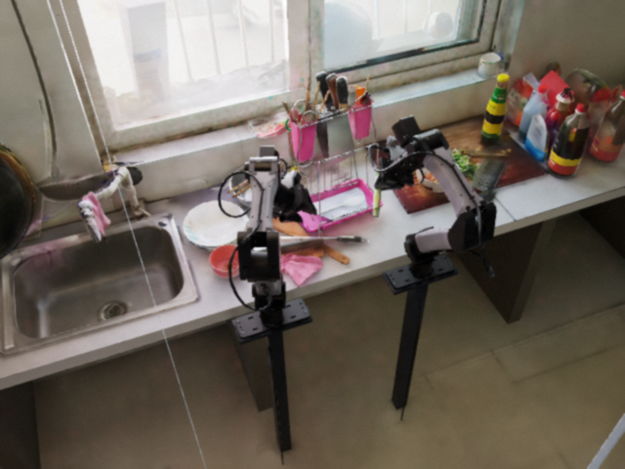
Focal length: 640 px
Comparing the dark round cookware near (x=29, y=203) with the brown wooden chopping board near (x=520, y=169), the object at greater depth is the brown wooden chopping board.
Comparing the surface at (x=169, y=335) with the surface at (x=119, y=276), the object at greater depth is the surface at (x=119, y=276).
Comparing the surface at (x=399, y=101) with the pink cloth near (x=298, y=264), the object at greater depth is the surface at (x=399, y=101).
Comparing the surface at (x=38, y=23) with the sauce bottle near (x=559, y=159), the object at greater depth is the sauce bottle near (x=559, y=159).
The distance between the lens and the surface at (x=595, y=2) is 224 cm.
